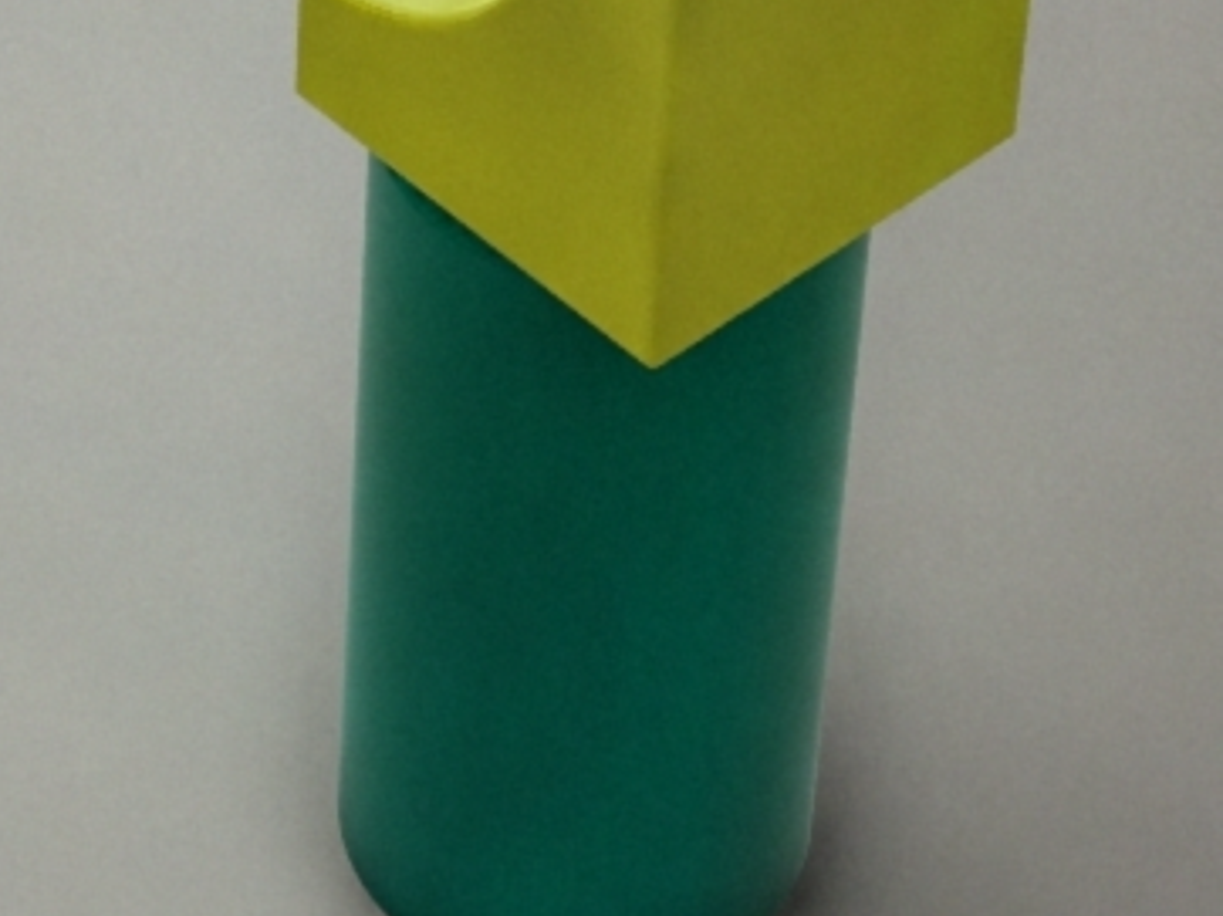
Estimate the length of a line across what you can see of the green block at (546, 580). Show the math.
Actual size ~ 2.8 cm
Opposite edges: (348, 560), (834, 609)
Size in the image = sqrt((834 - 348)**2 + (609 - 560)**2) = 488 px
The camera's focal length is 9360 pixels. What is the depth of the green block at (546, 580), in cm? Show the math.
Distance = focal length * actual size / size in the image = 9360 * 2.8 / 488 = 53.7 cm
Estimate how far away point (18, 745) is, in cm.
57.1
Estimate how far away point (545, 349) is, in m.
0.519
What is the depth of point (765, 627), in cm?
53.8
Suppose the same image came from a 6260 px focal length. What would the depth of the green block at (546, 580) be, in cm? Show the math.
Distance = focal length * actual size / size in the image = 6260 * 2.8 / 488 = 35.9 cm
